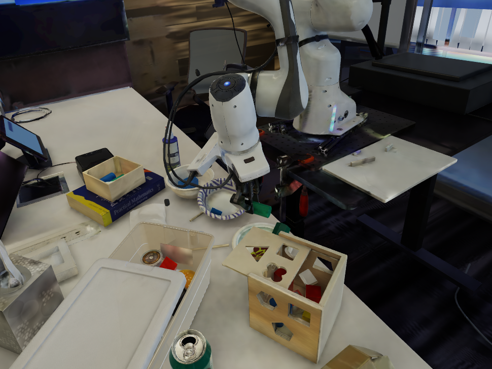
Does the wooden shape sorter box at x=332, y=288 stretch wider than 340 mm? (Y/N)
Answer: N
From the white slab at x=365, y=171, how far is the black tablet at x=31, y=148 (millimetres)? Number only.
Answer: 1115
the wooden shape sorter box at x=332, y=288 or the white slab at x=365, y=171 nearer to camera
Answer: wooden shape sorter box
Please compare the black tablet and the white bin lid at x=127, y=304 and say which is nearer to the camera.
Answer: white bin lid
